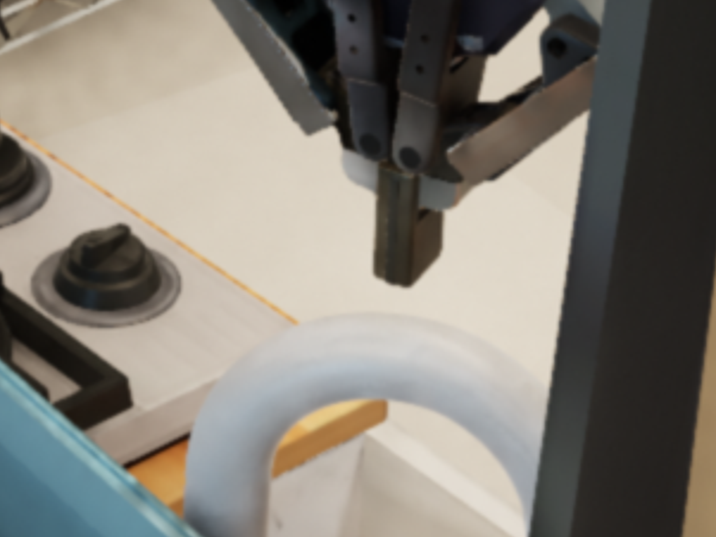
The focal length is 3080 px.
1. Where along the depth axis is the point at (189, 464), counting from the camera? A rough figure will do.
It's about 0.7 metres away.
2. Where along the depth axis is the point at (700, 283), counting from the camera? A rough figure will do.
Maybe 0.5 metres.
3. Estimate depth: the point at (120, 29). A rough figure will do.
Roughly 2.4 metres.
4. Which of the point at (702, 141) and the point at (184, 70) is at the greater distance from the camera?
The more distant is the point at (184, 70).
5. Please give distance of the point at (286, 302) from the point at (184, 70). A rough figure will do.
Just about 0.3 metres.
6. For this image, determine the depth of the point at (286, 302). A rough figure will do.
The depth is 2.1 metres.
7. depth from camera for the point at (362, 205)
A rough figure will do.
It's roughly 2.2 metres from the lens.
